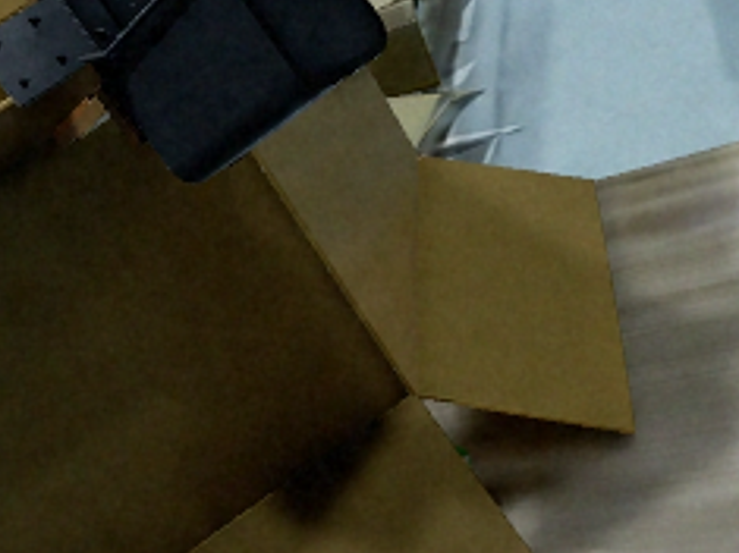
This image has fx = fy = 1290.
Please determine how far apart the surface at x=400, y=168 and the surface at x=259, y=340 are. Use centimeters.
25.8 centimetres
Is the surface at x=382, y=498 out past 140 centimetres from the camera?
no
Camera-to-surface at x=400, y=168 range, in centimeters?
94.7 centimetres
